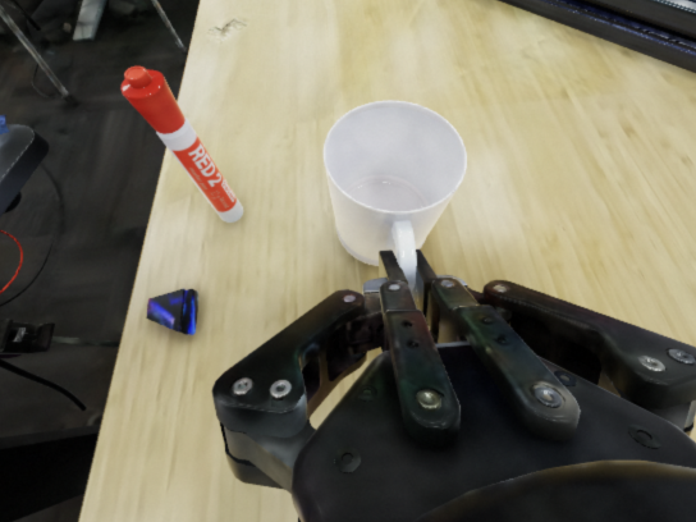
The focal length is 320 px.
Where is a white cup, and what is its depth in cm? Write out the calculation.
Position in the image: (371, 146)
Endpoints: (350, 254), (418, 105)
Span in the image = √((418 - 350)² + (254 - 105)²) = 164 px
Physical span ≈ 10.1 cm
Distance from the camera = focal length · physical span / span in the image = 320 · 10.1 / 164 = 19.7 cm
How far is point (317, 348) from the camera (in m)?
0.098
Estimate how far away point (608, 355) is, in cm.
8.7
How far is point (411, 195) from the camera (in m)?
0.231
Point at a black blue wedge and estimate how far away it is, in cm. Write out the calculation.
Position in the image: (183, 303)
Endpoints: (170, 328), (174, 291)
Span in the image = √((174 - 170)² + (328 - 291)²) = 37 px
Physical span ≈ 2.2 cm
Distance from the camera = focal length · physical span / span in the image = 320 · 2.2 / 37 = 19.0 cm
